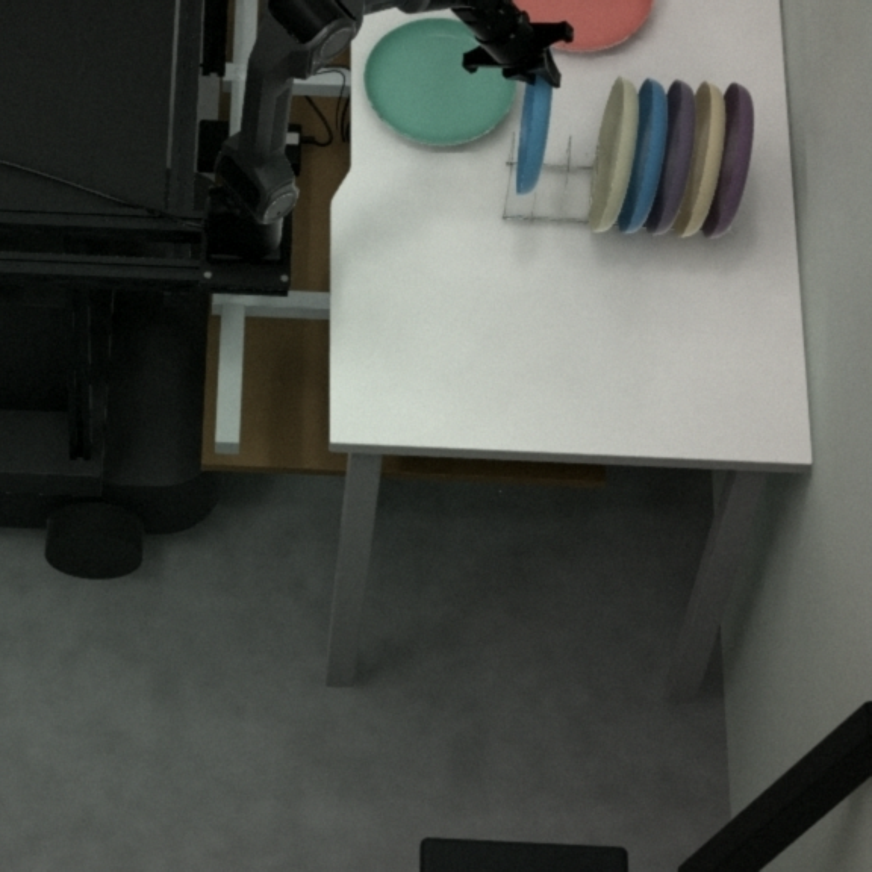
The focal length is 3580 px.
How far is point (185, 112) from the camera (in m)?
4.557
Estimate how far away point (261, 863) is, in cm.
493.2
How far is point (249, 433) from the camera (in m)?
4.626
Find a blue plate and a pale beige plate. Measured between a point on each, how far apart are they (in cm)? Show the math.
Blue plate: pixel (536, 123), depth ≈ 433.9 cm
Pale beige plate: pixel (618, 127), depth ≈ 455.4 cm
Difference in the image plane ≈ 13.1 cm
Depth difference = 455.4 - 433.9 = 21.5 cm
Straight-line distance = √(difference in the image plane² + depth difference²) = √(13.1² + 21.5²) = 25.2 cm
